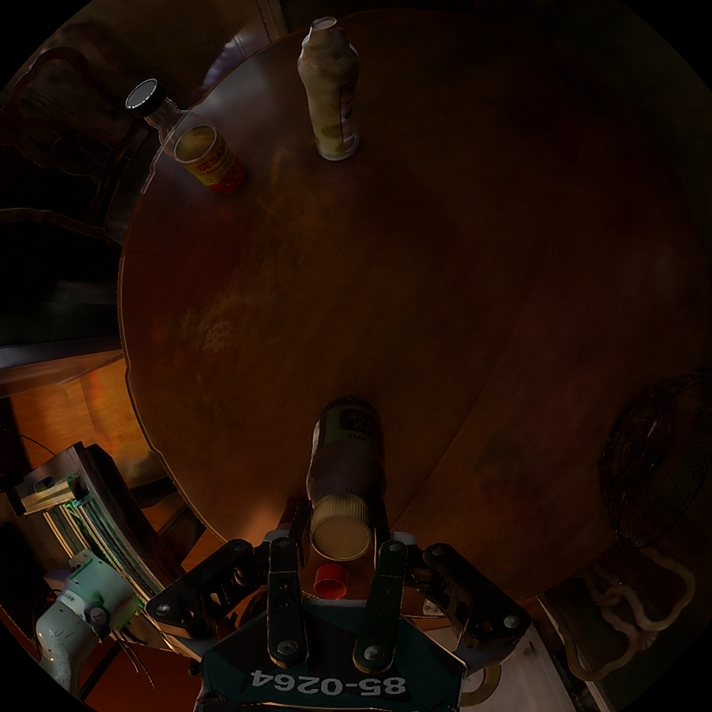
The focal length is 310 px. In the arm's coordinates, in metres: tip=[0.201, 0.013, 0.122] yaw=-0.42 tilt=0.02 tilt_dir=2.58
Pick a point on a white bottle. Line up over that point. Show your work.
White bottle: pixel (326, 91)
Going straight down, the gripper lands at: (352, 418)
Offset right in the picture ~ -0.020 m
Offset up in the picture ~ 0.323 m
Picture right, in the arm's axes = (cos(yaw), sin(yaw)) = (cos(-0.42), sin(-0.42)) = (0.913, -0.408)
Picture up, in the arm's axes = (-sin(yaw), cos(yaw)) = (0.408, 0.913)
Move = offset right * picture right + offset up * picture up = -0.020 * (0.913, -0.408) + 0.323 * (0.408, 0.913) = (0.114, 0.303) m
Goal = tip + move = (0.201, 0.013) + (0.114, 0.303) = (0.315, 0.316) m
Distance to move = sqrt(0.114**2 + 0.303**2) = 0.324 m
Already lined up (within 0.02 m)? 0.324 >= 0.02, so no
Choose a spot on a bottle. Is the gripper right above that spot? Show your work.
Bottle: pixel (201, 158)
Going straight down, the gripper lands at: (352, 418)
Offset right in the picture ~ -0.156 m
Offset up in the picture ~ 0.287 m
Picture right, in the arm's axes = (cos(yaw), sin(yaw)) = (cos(-0.42), sin(-0.42)) = (0.913, -0.408)
Picture up, in the arm's axes = (-sin(yaw), cos(yaw)) = (0.408, 0.913)
Move = offset right * picture right + offset up * picture up = -0.156 * (0.913, -0.408) + 0.287 * (0.408, 0.913) = (-0.025, 0.326) m
Goal = tip + move = (0.201, 0.013) + (-0.025, 0.326) = (0.176, 0.339) m
Distance to move = sqrt((-0.025)**2 + 0.326**2) = 0.327 m
Lined up (within 0.02 m)? 0.327 >= 0.02, so no
